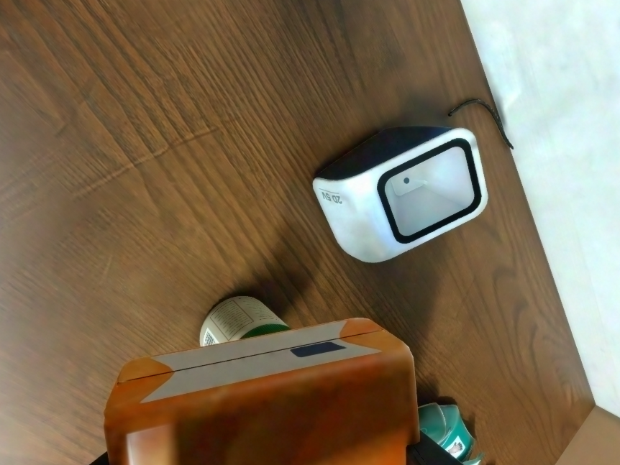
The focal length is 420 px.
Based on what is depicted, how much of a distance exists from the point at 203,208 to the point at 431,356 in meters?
0.370

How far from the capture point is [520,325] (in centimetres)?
65.1

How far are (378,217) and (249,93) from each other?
0.475ft

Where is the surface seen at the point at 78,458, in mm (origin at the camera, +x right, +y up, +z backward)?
(-184, -179, -333)

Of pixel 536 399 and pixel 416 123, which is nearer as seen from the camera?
pixel 416 123

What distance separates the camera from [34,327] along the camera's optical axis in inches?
11.47

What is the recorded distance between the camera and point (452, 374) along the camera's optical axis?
1.924ft

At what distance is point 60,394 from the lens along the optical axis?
1.025 feet

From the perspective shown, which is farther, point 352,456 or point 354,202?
point 354,202

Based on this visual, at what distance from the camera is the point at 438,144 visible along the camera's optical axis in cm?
33.7

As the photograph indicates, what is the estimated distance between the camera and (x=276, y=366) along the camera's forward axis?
74mm

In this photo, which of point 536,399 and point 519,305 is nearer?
point 519,305

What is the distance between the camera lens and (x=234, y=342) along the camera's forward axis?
88 mm

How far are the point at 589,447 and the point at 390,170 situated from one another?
874 millimetres

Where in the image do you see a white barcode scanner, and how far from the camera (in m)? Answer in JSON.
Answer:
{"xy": [421, 199], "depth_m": 0.390}

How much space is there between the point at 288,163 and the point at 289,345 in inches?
11.53

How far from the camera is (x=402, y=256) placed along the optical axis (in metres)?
0.471

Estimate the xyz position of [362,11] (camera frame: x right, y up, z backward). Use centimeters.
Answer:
(4.6, 19.1, -36.5)
